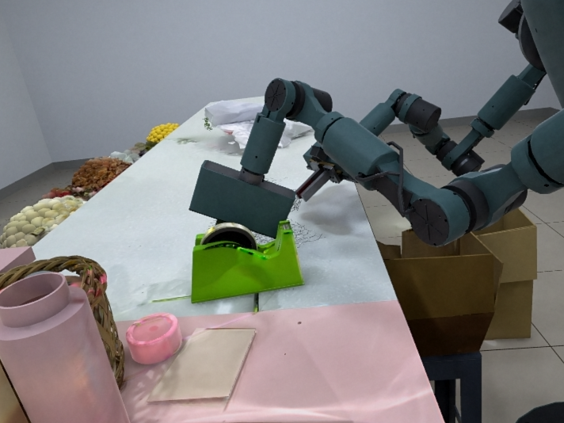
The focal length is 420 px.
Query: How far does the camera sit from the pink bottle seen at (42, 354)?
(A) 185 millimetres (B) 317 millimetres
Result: B
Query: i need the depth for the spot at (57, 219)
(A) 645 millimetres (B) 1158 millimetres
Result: B
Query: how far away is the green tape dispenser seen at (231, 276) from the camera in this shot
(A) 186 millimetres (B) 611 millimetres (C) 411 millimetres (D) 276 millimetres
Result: B
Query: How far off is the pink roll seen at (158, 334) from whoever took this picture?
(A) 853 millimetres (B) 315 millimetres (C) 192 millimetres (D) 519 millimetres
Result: D
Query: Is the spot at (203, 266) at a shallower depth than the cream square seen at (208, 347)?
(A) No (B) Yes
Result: A
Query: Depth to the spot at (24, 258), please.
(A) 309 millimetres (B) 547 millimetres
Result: B
